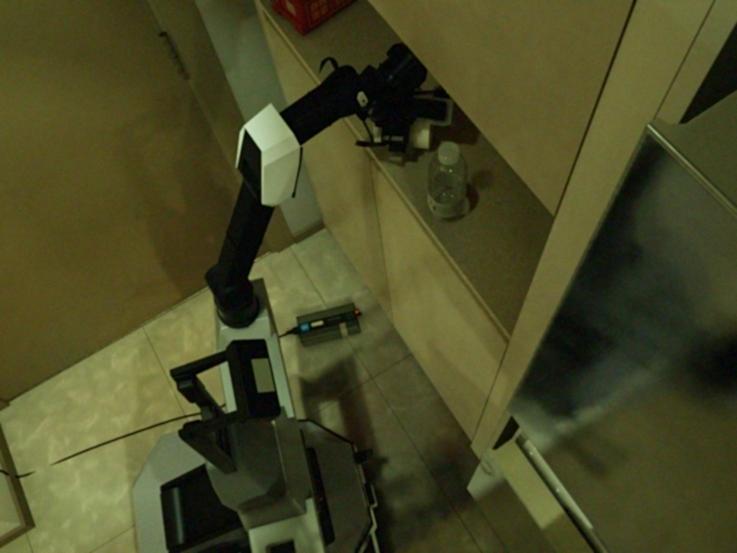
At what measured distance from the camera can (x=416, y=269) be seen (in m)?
1.412

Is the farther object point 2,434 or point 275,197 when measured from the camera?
point 2,434

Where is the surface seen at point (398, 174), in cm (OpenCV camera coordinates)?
(5.5, -18.9, 119.4)

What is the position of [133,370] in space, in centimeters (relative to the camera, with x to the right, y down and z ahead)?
(-82.3, 32.7, 225.1)

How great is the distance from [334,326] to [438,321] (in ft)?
2.514

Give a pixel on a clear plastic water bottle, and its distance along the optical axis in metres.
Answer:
[444, 198], 1.064 metres

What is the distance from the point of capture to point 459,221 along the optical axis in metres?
1.144

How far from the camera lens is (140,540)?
176.7 centimetres

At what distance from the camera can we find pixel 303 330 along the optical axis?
2.201 m

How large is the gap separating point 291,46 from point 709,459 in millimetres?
1166

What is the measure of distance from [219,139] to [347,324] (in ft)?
2.540

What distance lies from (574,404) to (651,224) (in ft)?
1.100

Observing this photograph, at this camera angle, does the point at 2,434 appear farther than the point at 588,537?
Yes

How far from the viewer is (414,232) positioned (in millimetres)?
1249

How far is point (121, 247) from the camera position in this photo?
189.7cm

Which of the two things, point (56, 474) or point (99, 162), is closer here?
point (99, 162)

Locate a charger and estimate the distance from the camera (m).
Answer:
[337, 318], 2.208 m

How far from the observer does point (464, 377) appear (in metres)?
1.548

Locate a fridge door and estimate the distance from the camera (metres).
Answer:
(536,518), 1.228 metres

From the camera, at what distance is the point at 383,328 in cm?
223.6
